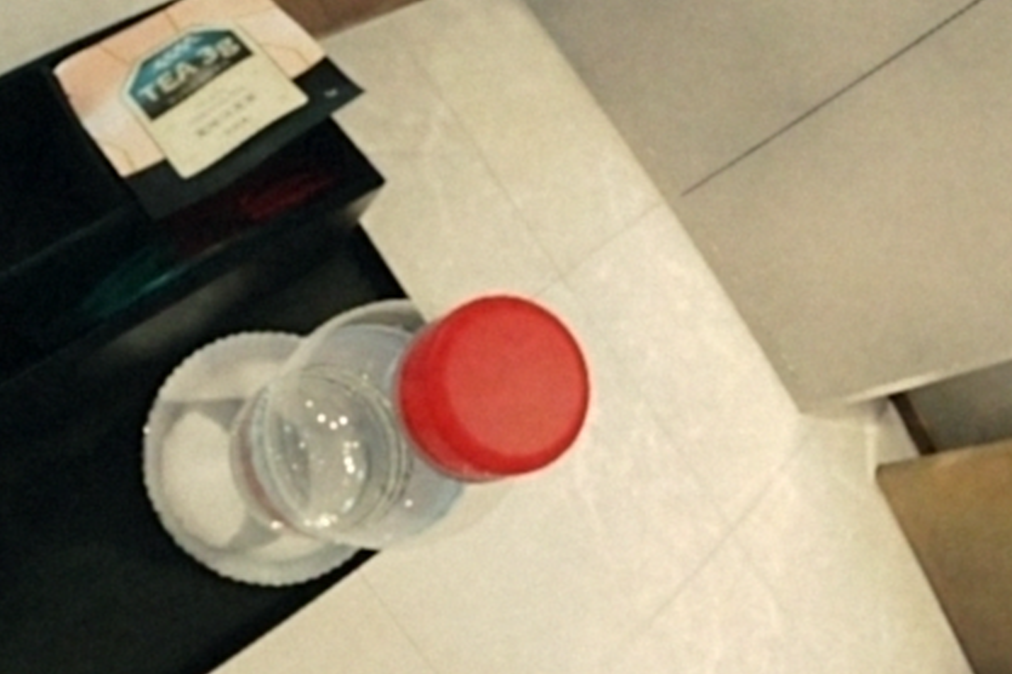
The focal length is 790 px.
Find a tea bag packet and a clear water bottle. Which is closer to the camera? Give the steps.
Tea bag packet: at (188, 124), depth ≈ 26.5 cm
Clear water bottle: at (345, 459), depth ≈ 15.7 cm
Compare the depths: 15.7 < 26.5
Closer: clear water bottle
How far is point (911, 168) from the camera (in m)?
1.10
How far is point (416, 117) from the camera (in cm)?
141.7
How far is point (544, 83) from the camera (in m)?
1.56
